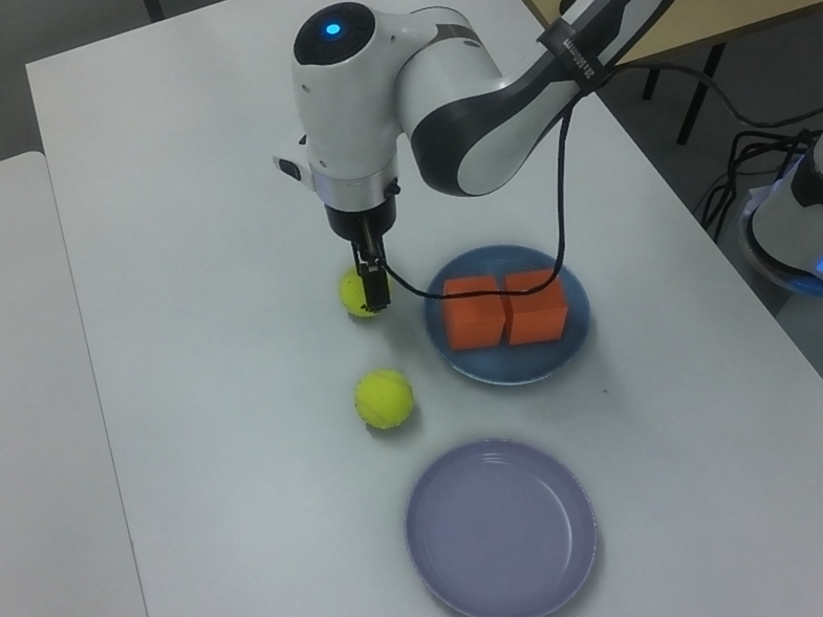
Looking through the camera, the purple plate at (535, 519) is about 80 cm away.
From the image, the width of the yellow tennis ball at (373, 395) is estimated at 7 cm.
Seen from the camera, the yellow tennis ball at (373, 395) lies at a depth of 82 cm.
